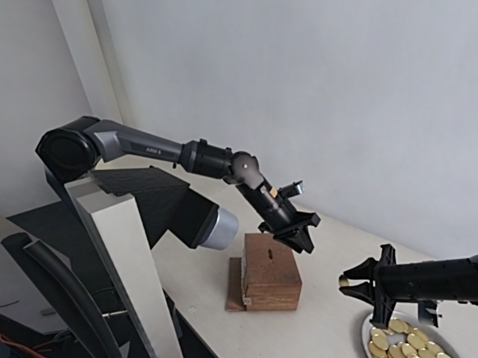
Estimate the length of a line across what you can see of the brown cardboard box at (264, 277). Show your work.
Physical size: about 22.0 cm
Edges: (264, 232), (264, 311)
Size in pixels = 311 - 232 = 79 px
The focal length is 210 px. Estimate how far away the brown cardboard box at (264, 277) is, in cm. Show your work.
Distance from the camera = focal length * physical size / size in pixels = 210 * 22.0 / 79 = 58.5 cm
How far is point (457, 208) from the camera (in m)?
0.622
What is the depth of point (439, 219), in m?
0.661
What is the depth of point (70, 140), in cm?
27.6
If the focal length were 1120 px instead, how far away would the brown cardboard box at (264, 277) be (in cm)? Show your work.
Distance from the camera = focal length * physical size / size in pixels = 1120 * 22.0 / 79 = 311.9 cm
